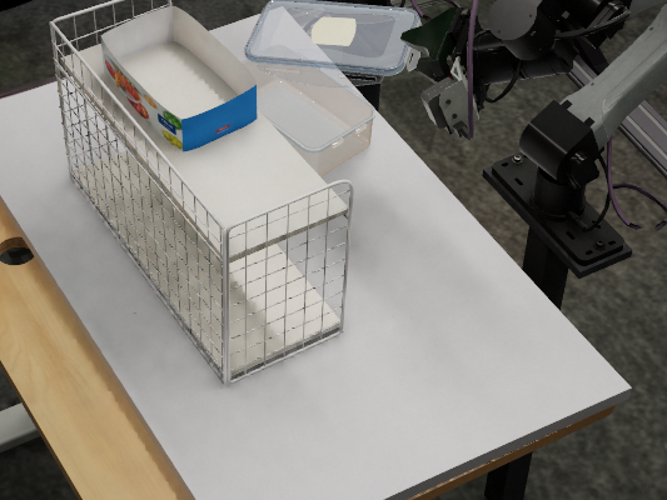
(1) Do you think point (578,299) or point (239,161) is closer to the camera? Return JSON.
Solution: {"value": "point (239,161)"}
(2) What is the range offset of point (14,476) behind point (178,233)? (Unit: m) Return JSON.
Solution: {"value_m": 0.51}
(3) Is the distance from the camera to point (457,13) greater than the distance to point (601,478)? Return JSON.
Solution: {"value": false}
(4) What is the distance between the card sleeve at pixel (148,31) and point (66,155), measured point to point? (Unit: m) Return JSON.
Solution: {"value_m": 0.21}
(5) In this image, is the card sleeve at pixel (148,31) over 1 m away from the camera? Return JSON.
Solution: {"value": true}
(6) What's the distance between point (178,233) and point (601,478)? (Unit: m) Return JSON.
Solution: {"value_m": 0.89}
